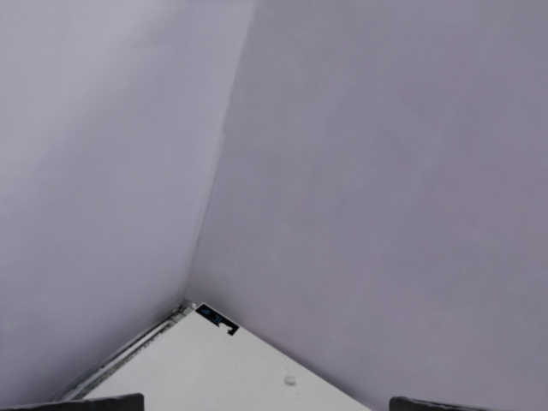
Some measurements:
> depth of the spot at pixel (205,243)
In meters, please. Leave out the unit.
0.618
> depth of the spot at pixel (529,8)
In meters, please. Leave out the unit.
0.341
> depth of the spot at pixel (532,328)
In meters, please. Leave out the unit.
0.398
